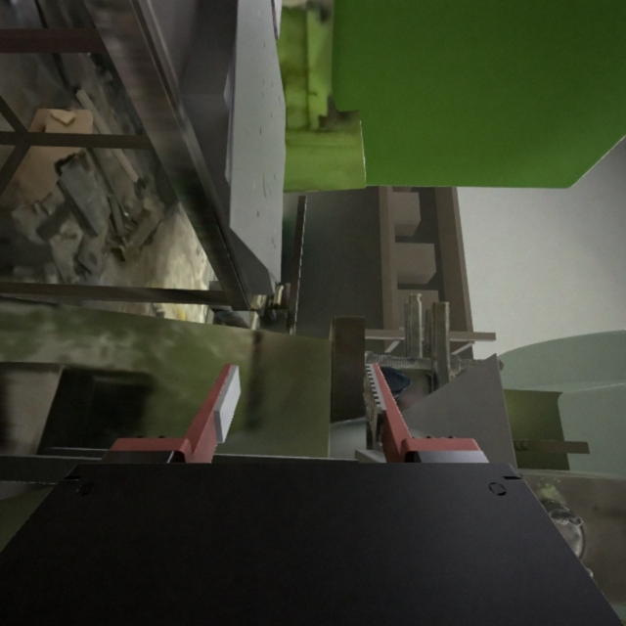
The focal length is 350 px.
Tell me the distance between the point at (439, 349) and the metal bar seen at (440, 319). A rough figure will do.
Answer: 0.05 metres
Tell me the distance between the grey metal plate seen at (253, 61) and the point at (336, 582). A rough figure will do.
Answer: 0.34 metres
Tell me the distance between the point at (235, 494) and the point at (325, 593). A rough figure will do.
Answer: 0.04 metres
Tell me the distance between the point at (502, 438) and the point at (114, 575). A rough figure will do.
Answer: 0.22 metres
